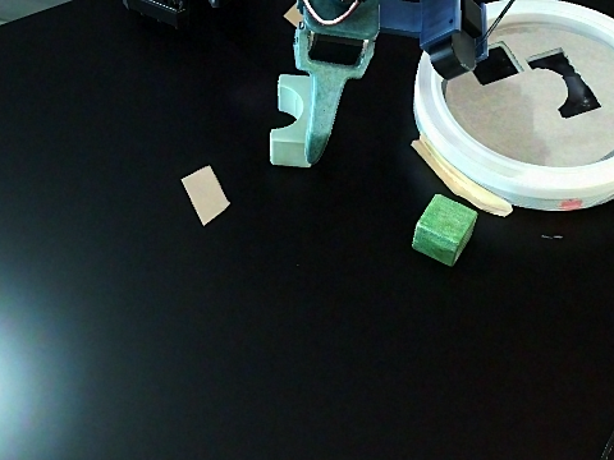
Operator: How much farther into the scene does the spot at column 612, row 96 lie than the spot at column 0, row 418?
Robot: About 0.114 m
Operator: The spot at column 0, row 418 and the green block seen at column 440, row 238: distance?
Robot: About 0.286 m
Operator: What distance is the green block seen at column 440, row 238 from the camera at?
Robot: About 0.545 m
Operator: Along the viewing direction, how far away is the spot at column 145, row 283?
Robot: About 0.555 m
